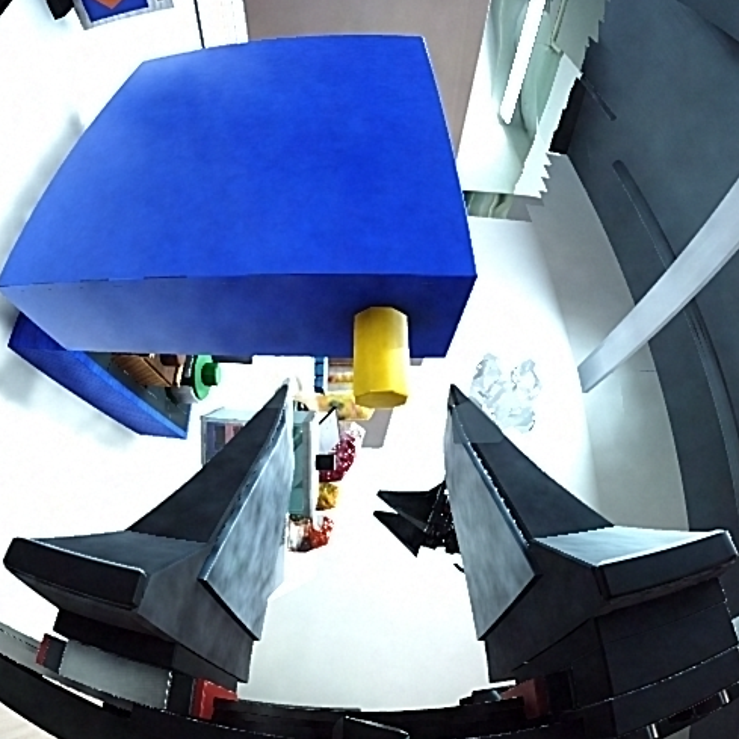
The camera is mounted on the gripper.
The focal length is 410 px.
est. distance the case located at (327, 170) to the cap located at (203, 381) ... 20.5 centimeters.
dist the spot at pixel (166, 488) to the spot at pixel (423, 94) ... 38.7 centimeters.
Euclidean the spot at pixel (398, 236)–the spot at pixel (393, 41) ... 14.4 centimeters.
the case located at (327, 170) depth value ... 12.3 centimeters.
nearest pick (the spot at pixel (8, 414), the cap located at (203, 381)) ... The spot at pixel (8, 414).
